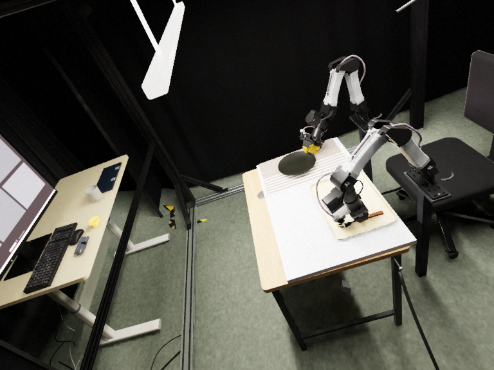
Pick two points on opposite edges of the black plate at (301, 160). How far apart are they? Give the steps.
Actual span ~ 20.9 cm
Edge pixels: (278, 169), (315, 157)
Apparent span = sqrt((315 - 278)**2 + (169 - 157)**2) = 39 px
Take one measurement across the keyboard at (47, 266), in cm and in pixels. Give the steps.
Actual span ~ 42.7 cm
Edge pixels: (35, 291), (69, 224)
Apparent span = sqrt((69 - 35)**2 + (291 - 224)**2) = 75 px
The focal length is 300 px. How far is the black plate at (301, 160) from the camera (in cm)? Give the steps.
Depth = focal length * actual span / apparent span = 300 * 20.9 / 39 = 160.8 cm
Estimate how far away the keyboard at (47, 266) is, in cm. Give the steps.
Depth = focal length * actual span / apparent span = 300 * 42.7 / 75 = 170.8 cm
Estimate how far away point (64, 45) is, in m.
2.252
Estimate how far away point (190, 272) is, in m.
2.233
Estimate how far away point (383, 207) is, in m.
1.272
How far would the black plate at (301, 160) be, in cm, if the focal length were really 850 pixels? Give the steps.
Depth = focal length * actual span / apparent span = 850 * 20.9 / 39 = 455.5 cm
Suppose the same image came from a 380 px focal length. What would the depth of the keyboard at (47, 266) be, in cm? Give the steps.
Depth = focal length * actual span / apparent span = 380 * 42.7 / 75 = 216.3 cm
